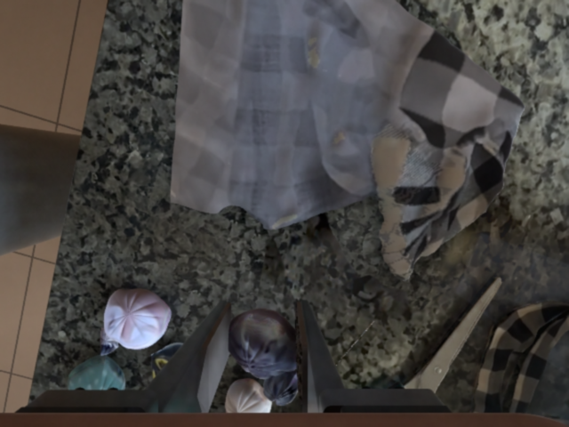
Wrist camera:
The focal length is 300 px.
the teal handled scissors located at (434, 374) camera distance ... 0.219m.
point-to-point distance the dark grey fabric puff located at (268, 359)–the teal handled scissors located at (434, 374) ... 0.153m.
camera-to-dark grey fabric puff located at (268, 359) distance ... 0.134m.
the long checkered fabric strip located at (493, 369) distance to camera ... 0.222m.
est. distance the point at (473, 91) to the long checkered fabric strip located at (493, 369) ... 0.196m.
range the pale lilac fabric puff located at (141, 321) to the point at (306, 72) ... 0.186m.
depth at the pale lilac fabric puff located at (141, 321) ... 0.189m.
